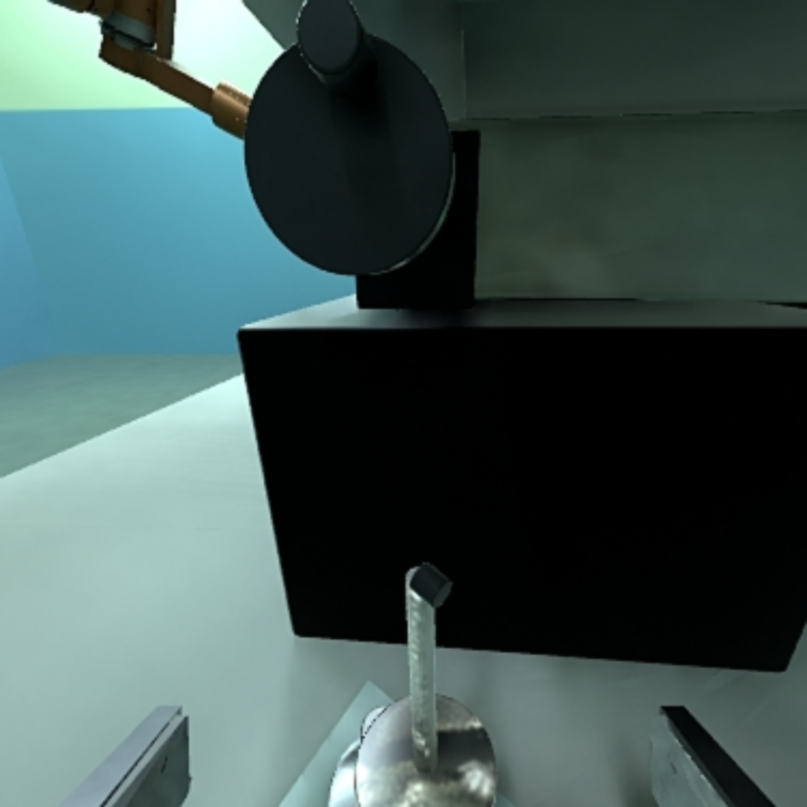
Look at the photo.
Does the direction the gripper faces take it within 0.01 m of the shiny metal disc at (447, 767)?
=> Nope.
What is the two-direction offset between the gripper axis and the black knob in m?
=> left by 0.02 and up by 0.12
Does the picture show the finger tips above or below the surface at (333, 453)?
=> Below.
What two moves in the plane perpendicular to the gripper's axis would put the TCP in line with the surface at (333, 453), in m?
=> left by 0.03 and up by 0.05
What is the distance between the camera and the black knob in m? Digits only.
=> 0.09
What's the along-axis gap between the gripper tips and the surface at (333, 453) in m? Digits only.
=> 0.07
